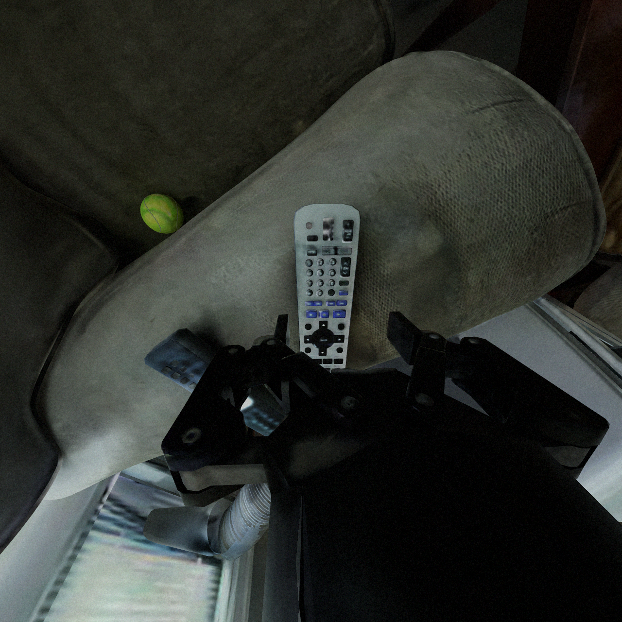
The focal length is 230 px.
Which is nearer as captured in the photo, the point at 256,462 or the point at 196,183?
the point at 256,462

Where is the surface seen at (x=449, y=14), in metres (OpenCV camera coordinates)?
(0.227, -0.486, 0.375)

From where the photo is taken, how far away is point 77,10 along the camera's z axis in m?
0.268

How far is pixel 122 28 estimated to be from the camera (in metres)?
0.279

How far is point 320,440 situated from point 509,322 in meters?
0.372

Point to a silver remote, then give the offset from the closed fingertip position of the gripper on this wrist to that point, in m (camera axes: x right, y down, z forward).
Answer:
(320,274), offset (-0.012, -0.037, 0.009)

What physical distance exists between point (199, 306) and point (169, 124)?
301 mm

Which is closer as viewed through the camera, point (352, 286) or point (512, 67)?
point (352, 286)

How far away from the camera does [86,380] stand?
285 millimetres

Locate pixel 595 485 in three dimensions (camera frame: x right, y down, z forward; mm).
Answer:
(260, 160, 209)

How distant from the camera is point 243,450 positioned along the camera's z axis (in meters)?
0.074

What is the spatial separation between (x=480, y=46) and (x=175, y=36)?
0.819m

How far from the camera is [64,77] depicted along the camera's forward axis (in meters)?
0.300

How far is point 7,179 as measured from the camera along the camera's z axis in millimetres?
306

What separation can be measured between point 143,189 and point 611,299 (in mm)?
1076

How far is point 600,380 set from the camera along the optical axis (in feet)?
0.761

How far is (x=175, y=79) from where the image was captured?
30.8cm

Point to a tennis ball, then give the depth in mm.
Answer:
[152, 205], 359 mm

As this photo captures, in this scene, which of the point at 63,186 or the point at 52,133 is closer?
the point at 52,133
